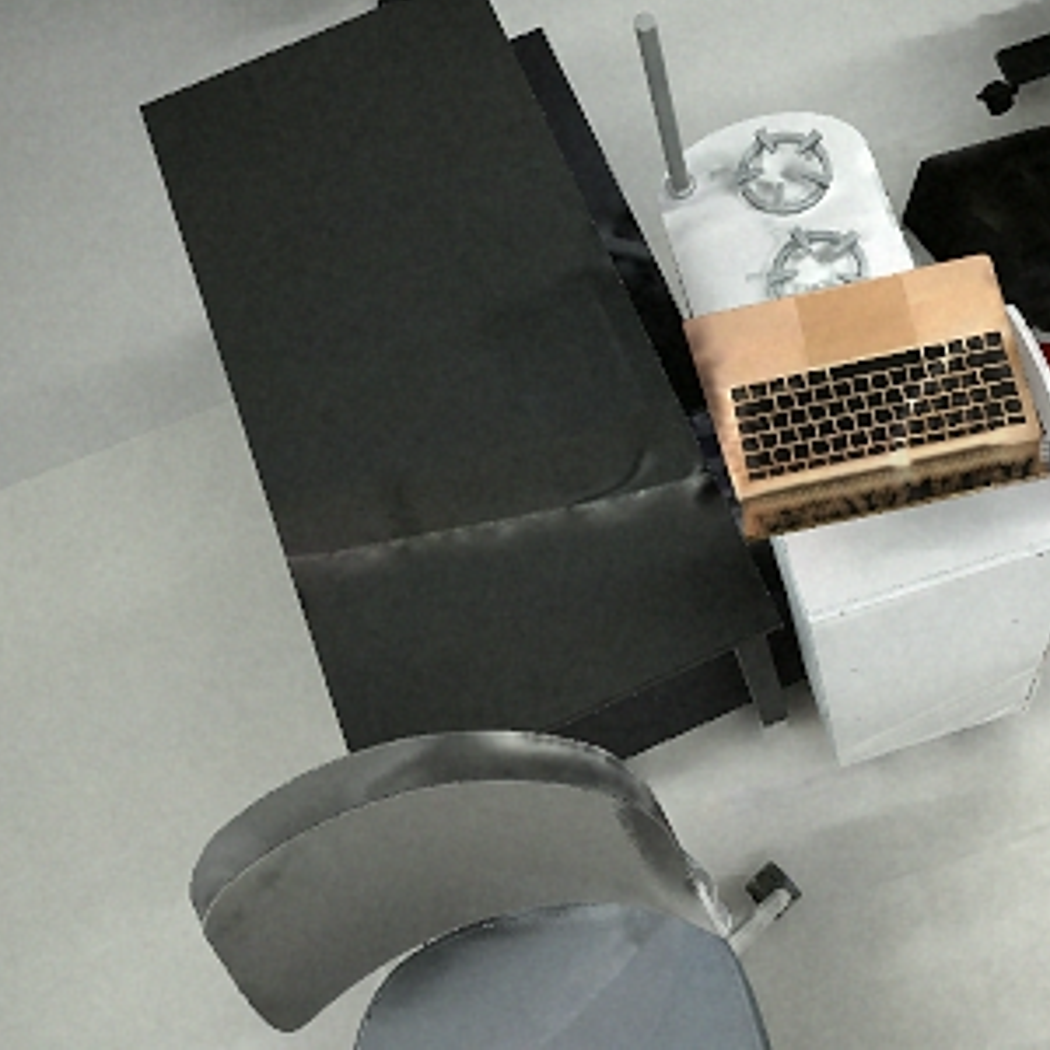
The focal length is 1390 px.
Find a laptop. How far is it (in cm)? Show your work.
Position in the image: (834, 379)
Endpoints: (717, 431), (1021, 364)
Size in the image = √((1021 - 717)² + (431 - 364)²) = 311 px
Actual size ≈ 30.8 cm
Depth = focal length · actual size / size in the image = 1390 · 30.8 / 311 = 137.7 cm
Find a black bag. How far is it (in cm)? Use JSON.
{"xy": [1020, 197], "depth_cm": 234.5}
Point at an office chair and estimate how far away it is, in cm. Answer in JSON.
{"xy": [344, 862], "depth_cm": 130.0}
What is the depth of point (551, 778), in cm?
125.4
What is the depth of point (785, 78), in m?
2.578
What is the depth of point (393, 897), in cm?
136.8
